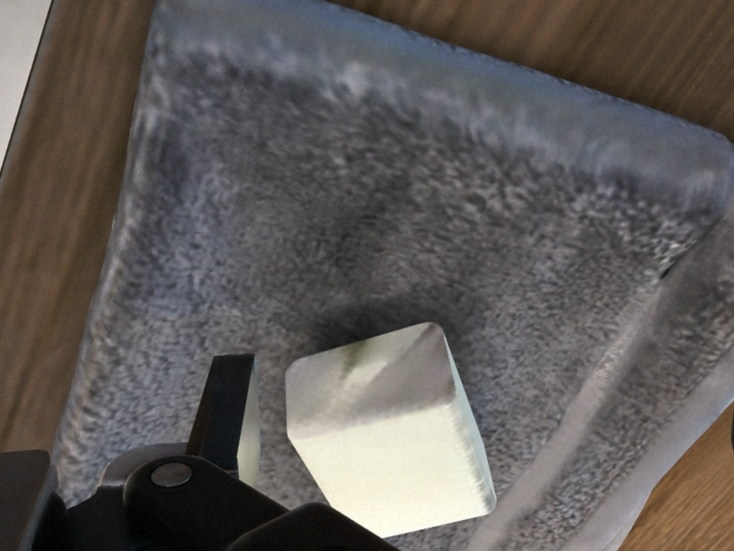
Depth to the spot at pixel (710,78), please.
Maybe 214 mm.

Roughly how far is the spot at pixel (522,245) from the spot at pixel (642,371) in the actual scene?
Close to 55 mm.

Is the spot at pixel (522,245) less than 500 mm from the camera?
Yes.

closest to cam between the spot at pixel (689,144) and the spot at pixel (642,371)?
Looks like the spot at pixel (689,144).

How long would a straight line from the spot at pixel (710,78) to the spot at pixel (624,411) be?
Roughly 88 mm.

